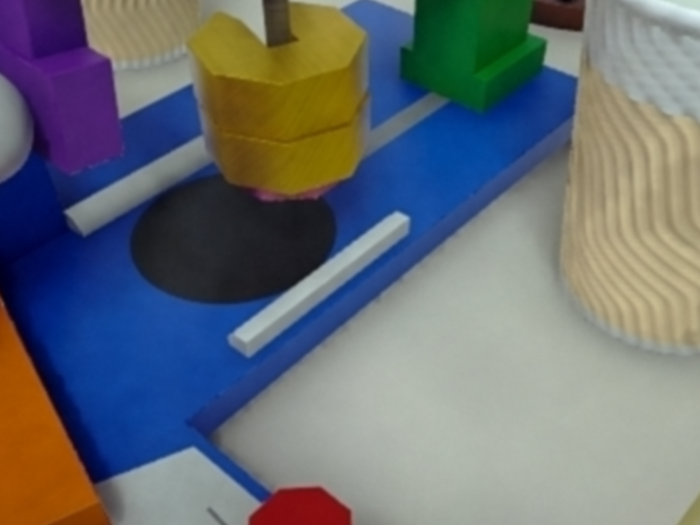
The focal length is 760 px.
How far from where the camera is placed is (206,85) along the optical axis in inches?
6.38

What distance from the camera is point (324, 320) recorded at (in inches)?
7.14

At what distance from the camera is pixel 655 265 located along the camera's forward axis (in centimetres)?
16.4

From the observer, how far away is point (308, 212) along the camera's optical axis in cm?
20.7

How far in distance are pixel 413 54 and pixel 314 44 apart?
0.299ft

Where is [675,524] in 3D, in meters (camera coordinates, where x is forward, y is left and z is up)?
(0.150, -0.067, -0.054)

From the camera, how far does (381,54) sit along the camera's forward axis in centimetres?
27.2

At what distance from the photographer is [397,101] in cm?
24.9

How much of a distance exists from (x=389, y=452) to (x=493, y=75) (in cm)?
12.7

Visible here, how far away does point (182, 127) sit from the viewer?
9.41 inches

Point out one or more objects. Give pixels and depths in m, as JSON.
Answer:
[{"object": "weight", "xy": [277, 101], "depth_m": 0.155}]

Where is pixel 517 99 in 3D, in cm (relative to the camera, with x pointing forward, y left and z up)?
(24.9, -5.4, 5.2)

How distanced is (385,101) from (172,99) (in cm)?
6.9

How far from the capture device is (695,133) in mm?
140

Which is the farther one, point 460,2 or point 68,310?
point 460,2

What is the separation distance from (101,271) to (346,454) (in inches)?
3.07

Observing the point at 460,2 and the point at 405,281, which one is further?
the point at 460,2

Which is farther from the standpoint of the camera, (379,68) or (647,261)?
(379,68)
